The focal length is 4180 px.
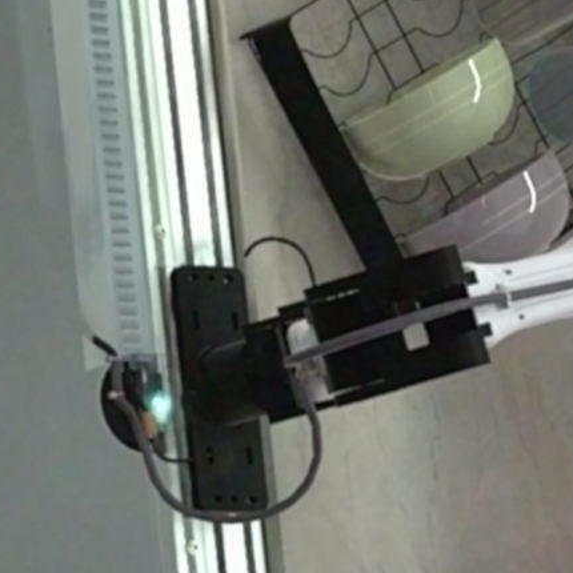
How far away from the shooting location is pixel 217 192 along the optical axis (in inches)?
135.08

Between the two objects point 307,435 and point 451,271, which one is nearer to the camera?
point 451,271

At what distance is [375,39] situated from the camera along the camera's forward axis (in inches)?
140.72

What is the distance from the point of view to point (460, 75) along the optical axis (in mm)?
3397

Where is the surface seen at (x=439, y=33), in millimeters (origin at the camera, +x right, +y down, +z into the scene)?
(132, -219, 3622)

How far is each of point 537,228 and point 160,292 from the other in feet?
1.03

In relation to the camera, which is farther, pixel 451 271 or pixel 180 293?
pixel 180 293

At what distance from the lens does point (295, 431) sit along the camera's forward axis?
3.43 m

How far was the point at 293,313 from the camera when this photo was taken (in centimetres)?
327.8

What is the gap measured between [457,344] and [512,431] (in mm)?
619

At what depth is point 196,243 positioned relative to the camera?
3405mm

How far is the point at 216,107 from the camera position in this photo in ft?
11.43

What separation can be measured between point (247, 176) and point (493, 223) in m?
0.21

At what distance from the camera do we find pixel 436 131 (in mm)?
3398

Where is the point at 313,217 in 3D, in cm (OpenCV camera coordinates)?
(2.3, -5.7, 348.8)

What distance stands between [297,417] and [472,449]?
0.28 meters
